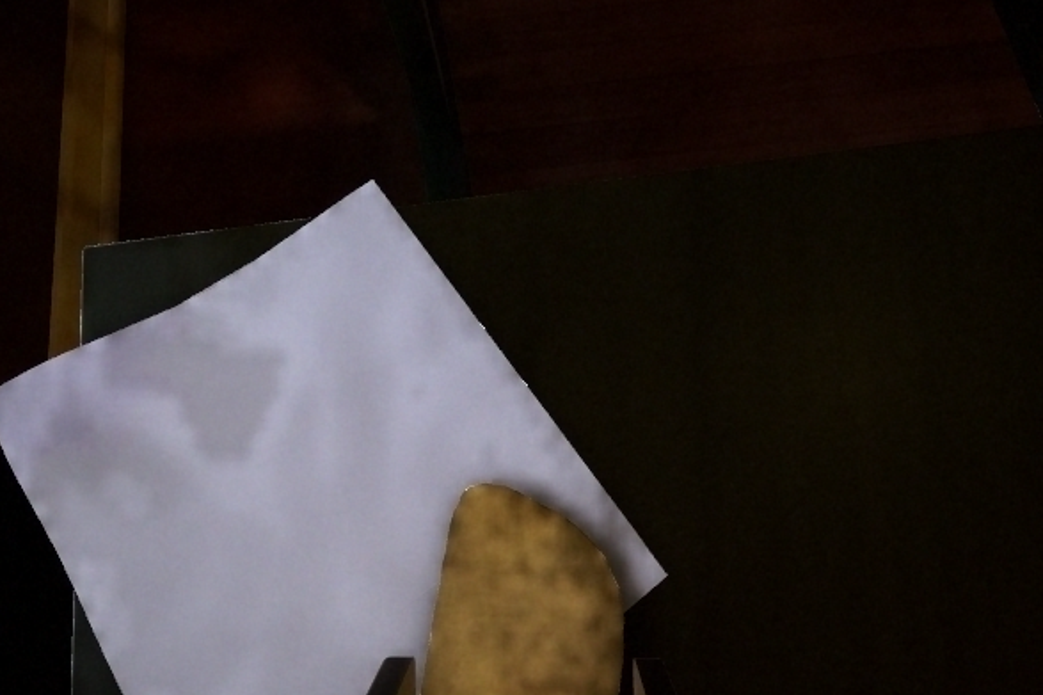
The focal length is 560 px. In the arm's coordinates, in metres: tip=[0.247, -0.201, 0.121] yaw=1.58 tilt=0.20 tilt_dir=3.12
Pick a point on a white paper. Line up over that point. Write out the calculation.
White paper: pixel (292, 543)
Where the gripper would land: (526, 653)
Offset right in the picture ~ -0.080 m
Offset up in the picture ~ 0.034 m
Picture right, in the arm's axes = (cos(yaw), sin(yaw)) = (cos(1.58), sin(1.58)) = (-0.009, 1.000)
Picture up, in the arm's axes = (-sin(yaw), cos(yaw)) = (-1.000, -0.009)
Move = offset right * picture right + offset up * picture up = -0.080 * (-0.009, 1.000) + 0.034 * (-1.000, -0.009) = (-0.033, -0.080) m
Goal = tip + move = (0.247, -0.201) + (-0.033, -0.080) = (0.214, -0.281) m
Distance to move = sqrt((-0.033)**2 + (-0.080)**2) = 0.087 m
Lined up to begin with (within 0.02 m)? 0.087 >= 0.02, so no
